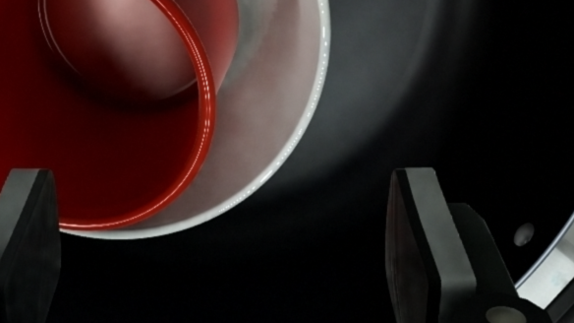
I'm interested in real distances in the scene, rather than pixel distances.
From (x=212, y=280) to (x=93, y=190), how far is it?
3.43 inches

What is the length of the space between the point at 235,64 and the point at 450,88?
3.53 inches

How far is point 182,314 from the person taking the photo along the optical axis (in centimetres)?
34.6

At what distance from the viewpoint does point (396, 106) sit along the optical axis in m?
0.382

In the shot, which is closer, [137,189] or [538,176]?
[137,189]

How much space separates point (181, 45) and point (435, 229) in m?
0.218

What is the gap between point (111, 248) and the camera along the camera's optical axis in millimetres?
373

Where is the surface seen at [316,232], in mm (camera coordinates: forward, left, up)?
(385, -12, -29)

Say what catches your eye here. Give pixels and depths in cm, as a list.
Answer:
- red mug (13,68): 32.4 cm

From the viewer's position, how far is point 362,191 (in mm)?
386

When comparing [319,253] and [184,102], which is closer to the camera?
[184,102]

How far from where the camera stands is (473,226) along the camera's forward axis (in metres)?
0.150

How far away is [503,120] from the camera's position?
348 millimetres

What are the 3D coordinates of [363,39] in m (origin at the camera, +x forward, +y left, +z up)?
(0.372, -0.030, 0.048)

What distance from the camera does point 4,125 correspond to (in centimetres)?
30.7

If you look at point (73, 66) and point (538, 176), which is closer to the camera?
point (538, 176)

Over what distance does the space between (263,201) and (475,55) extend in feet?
0.337

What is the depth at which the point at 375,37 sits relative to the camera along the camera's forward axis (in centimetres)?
37.3
